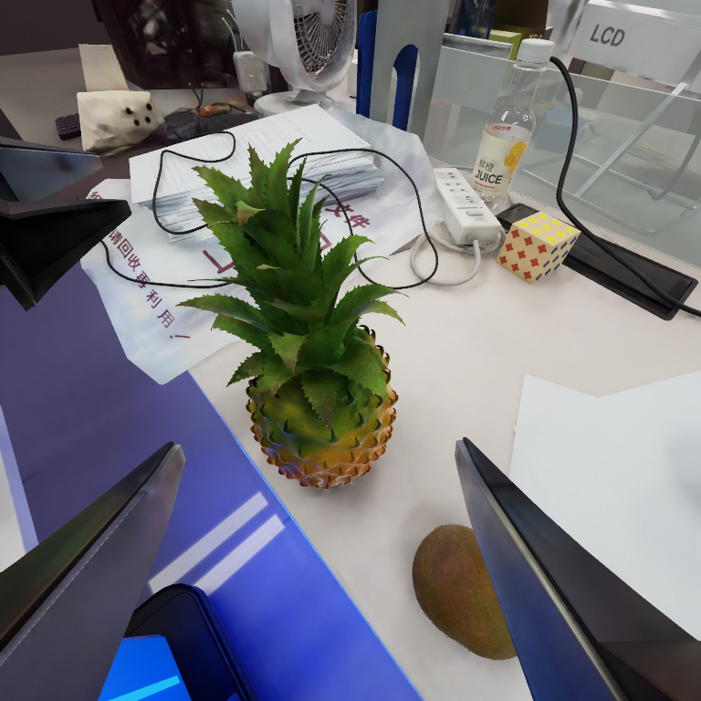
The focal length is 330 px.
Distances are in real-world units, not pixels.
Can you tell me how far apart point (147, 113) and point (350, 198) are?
1.576 feet

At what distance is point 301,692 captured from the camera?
708mm

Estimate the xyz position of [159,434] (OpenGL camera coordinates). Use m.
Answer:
(-0.618, -0.273, -1.065)

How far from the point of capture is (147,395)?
115.4 cm

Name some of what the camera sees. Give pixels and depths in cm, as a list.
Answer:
- black cable [580,224]: 41.4 cm
- tissue holder [100,106]: 59.9 cm
- pineapple [300,340]: 12.4 cm
- white paper sheets [541,408]: 30.5 cm
- clear drink bottle [511,122]: 43.5 cm
- white power strip [485,225]: 42.0 cm

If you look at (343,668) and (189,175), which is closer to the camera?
(189,175)

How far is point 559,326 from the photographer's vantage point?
37.4cm

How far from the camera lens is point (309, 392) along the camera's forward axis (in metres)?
0.149

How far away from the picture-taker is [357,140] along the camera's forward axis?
0.489 metres

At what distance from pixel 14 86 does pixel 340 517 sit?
4.603 ft

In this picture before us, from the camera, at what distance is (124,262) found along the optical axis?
411 millimetres

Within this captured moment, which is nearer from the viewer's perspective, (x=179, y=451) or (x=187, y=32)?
(x=179, y=451)

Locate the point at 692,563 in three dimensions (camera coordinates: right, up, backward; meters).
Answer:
(0.239, -0.149, -0.230)

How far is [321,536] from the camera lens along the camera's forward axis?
237 millimetres

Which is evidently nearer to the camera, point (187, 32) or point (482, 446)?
point (482, 446)

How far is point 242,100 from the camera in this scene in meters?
0.861

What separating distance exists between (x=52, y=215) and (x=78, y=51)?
1.605m

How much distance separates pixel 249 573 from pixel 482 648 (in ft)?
2.784
